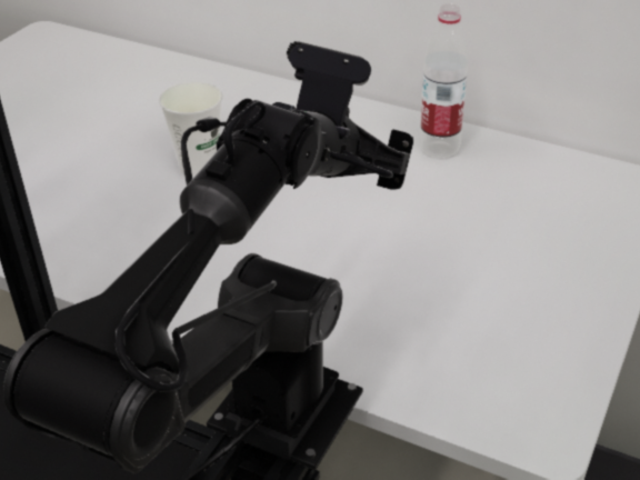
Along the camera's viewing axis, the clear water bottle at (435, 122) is 1.31 m out.
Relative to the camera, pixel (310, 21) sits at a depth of 1.48 m.
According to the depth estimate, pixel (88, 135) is 1.41 m from the camera.
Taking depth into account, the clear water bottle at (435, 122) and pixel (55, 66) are 0.69 m apart.
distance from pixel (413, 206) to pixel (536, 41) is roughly 0.31 m
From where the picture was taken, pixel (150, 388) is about 0.57 m away.
